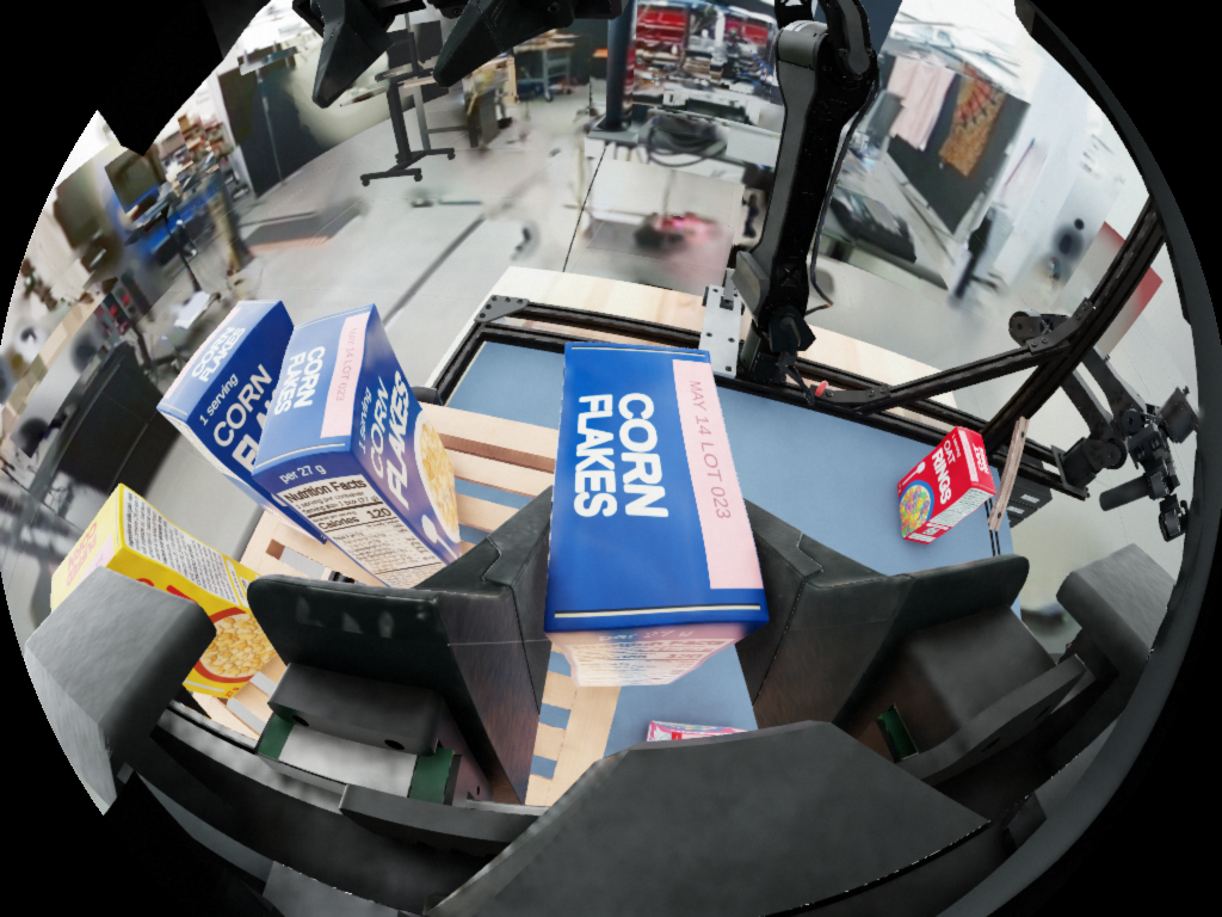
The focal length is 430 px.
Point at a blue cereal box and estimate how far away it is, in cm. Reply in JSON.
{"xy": [676, 594], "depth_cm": 7.0}
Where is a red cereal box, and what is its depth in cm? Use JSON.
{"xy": [962, 450], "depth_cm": 32.5}
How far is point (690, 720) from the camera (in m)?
0.314
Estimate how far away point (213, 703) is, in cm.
15.0
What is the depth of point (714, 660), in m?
0.343
